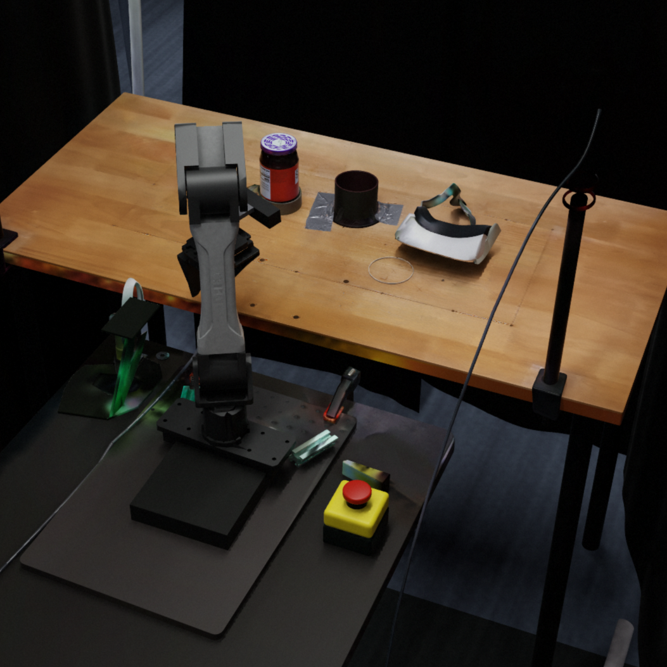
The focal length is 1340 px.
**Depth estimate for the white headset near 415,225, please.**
7.7 ft

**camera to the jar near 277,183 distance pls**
8.0 ft

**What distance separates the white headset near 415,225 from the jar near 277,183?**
0.9 ft

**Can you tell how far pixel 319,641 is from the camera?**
5.7 ft

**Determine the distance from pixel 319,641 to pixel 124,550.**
1.0 ft

